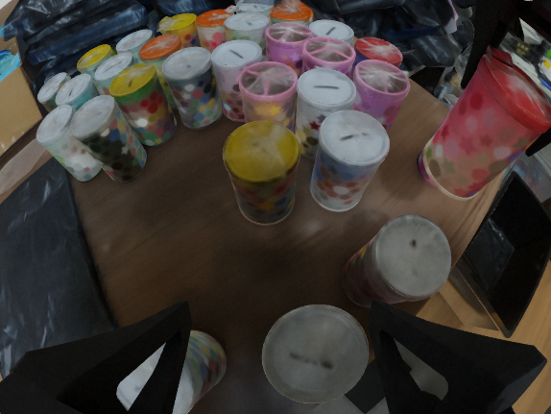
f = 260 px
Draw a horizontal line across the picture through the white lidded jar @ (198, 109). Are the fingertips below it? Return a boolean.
true

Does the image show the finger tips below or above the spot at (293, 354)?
above

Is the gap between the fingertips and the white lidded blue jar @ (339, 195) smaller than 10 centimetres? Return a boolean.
false

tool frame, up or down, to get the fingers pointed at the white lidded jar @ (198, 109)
up

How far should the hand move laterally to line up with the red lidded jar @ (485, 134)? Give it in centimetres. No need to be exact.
12 centimetres to the right

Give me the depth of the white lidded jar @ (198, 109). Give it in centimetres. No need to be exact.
approx. 31 centimetres

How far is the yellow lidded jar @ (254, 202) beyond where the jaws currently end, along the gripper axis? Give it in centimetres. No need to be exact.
approx. 13 centimetres

